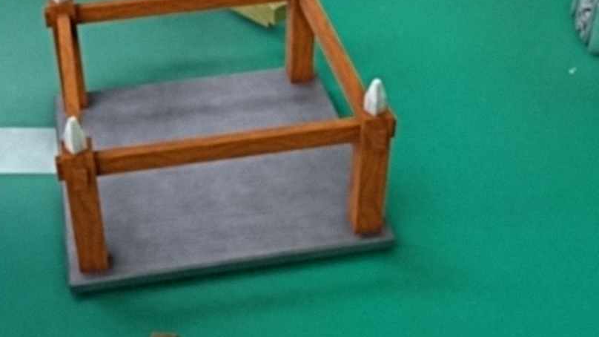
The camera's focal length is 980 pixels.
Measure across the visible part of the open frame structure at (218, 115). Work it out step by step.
Real size ≈ 16.9 cm
Opposite edges: (56, 133), (386, 97)
Size in pixels = √((386 − 56)² + (133 − 97)²) = 332 px
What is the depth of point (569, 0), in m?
0.78
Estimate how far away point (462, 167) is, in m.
0.62
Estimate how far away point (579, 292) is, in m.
0.53
